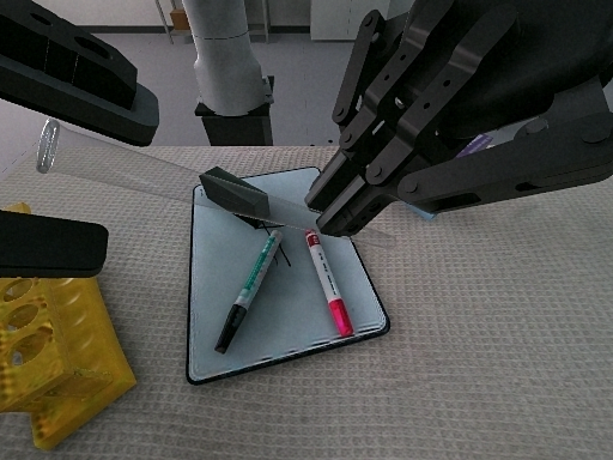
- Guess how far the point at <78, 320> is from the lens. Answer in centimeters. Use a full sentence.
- As far as I can tell, the point at <78, 320> is 26.7 centimetres from the camera.
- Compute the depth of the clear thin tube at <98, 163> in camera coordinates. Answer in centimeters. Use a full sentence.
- In camera coordinates, the clear thin tube at <98, 163> has a depth of 7.3 centimetres.
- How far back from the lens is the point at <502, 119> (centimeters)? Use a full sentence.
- From the viewpoint of this photo, the point at <502, 119> is 8.9 centimetres away.
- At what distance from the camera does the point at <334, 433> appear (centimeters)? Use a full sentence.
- Seen from the camera, the point at <334, 433> lies at a depth of 22.1 centimetres.
